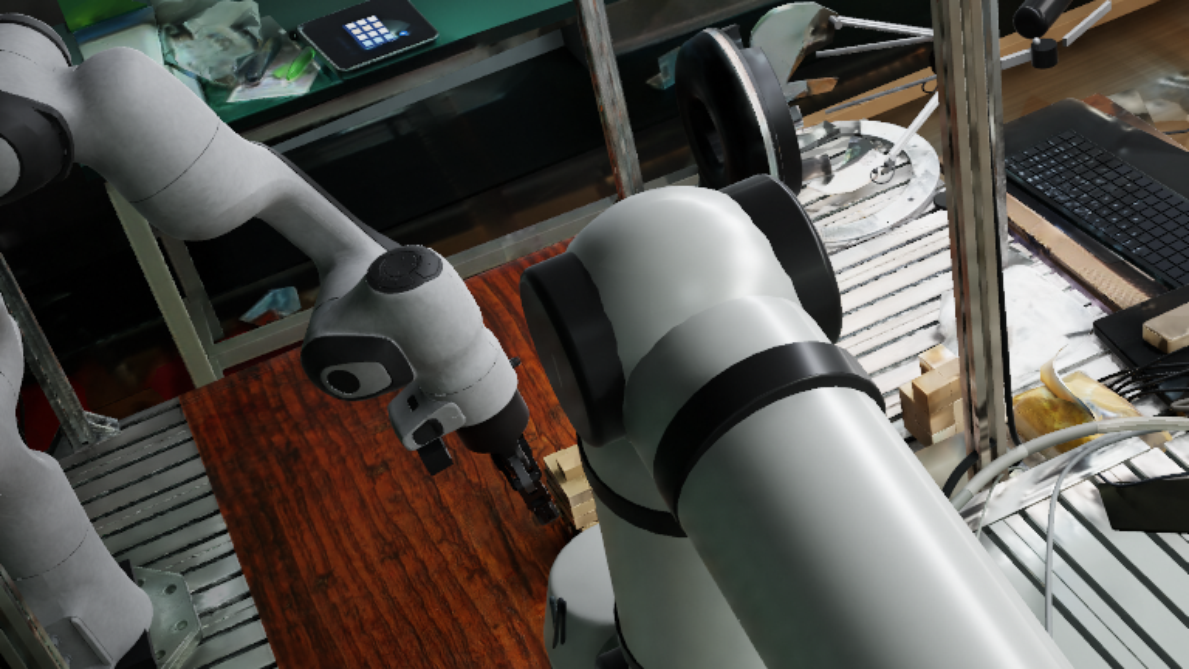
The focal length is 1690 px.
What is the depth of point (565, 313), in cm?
73.7
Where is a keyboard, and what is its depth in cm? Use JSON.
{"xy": [1078, 168], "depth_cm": 218.3}
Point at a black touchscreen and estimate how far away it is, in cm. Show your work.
Location: (369, 22)
Edge pixels: (316, 54), (423, 16)
Apparent span = √((423 − 316)² + (54 − 16)²) = 114 px
Actual span ≈ 19.4 cm
Distance = focal length × actual span ÷ apparent span = 1690 × 19.4 ÷ 114 = 287.6 cm
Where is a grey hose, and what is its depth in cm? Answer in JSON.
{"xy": [986, 471], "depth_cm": 163.1}
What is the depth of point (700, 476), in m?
0.694
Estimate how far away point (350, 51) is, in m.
2.835
